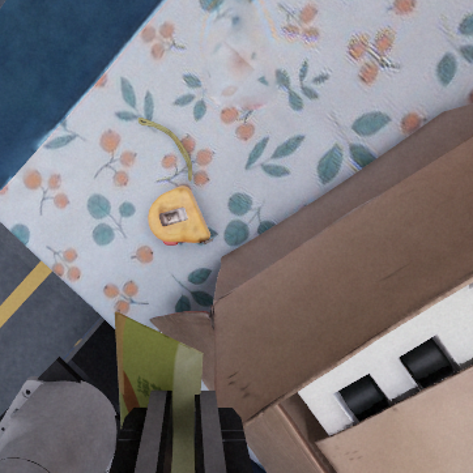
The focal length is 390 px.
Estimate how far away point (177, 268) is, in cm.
53.8
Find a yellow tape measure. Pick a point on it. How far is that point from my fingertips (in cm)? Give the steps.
Where the fingertips would meet: at (183, 431), depth ≈ 12.1 cm
Yellow tape measure: at (183, 222), depth ≈ 49.1 cm
Ahead = object depth − fingertip depth = 49.1 − 12.1 = 37.0 cm
Right of the fingertips ≈ -0.7 cm
Down from the fingertips ≈ -6.3 cm
Distance = √(ahead² + right² + down²) = √(37.0² + (-0.7)² + (-6.3)²) = 37.5 cm
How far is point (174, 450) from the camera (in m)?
0.135
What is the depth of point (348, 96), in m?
0.475
